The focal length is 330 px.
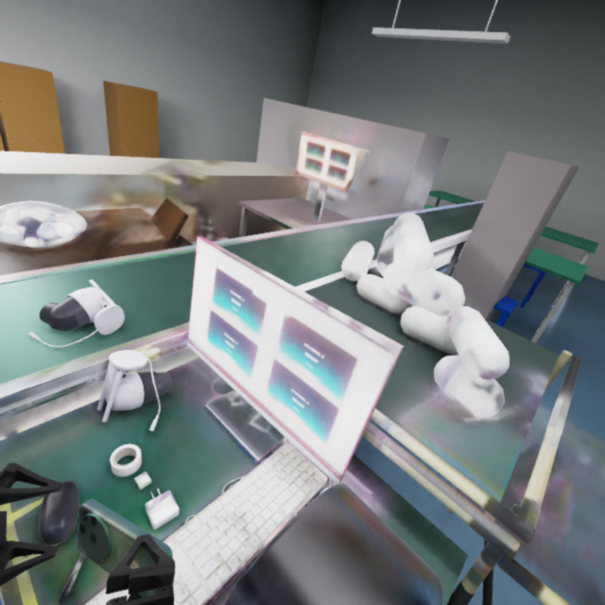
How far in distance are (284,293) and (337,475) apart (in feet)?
1.206

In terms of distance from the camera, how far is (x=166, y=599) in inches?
13.84

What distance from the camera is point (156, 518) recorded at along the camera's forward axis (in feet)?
1.962

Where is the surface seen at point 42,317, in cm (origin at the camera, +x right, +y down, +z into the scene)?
(-62.1, 3.5, 79.6)

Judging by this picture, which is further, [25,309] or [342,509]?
[25,309]

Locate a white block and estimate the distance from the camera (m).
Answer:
(158, 508), 0.613 m

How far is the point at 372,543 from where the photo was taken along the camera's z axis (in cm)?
47.1

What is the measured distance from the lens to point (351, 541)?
462 mm

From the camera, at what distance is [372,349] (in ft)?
1.766

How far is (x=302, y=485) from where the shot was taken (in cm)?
70.3

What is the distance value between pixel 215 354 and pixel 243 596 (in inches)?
20.10

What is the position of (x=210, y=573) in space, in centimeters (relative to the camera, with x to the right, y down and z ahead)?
(-15.0, 44.0, 54.3)

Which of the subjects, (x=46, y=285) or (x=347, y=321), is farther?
(x=46, y=285)

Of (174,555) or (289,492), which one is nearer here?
(174,555)

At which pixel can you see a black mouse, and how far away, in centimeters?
(66, 514), 56.7 centimeters

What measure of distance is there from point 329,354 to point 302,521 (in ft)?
0.838

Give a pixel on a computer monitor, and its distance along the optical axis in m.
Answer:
(333, 376), 0.603 m

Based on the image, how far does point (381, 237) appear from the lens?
1976 mm

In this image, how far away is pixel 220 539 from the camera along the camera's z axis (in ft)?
1.938

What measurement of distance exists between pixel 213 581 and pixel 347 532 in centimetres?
24.7
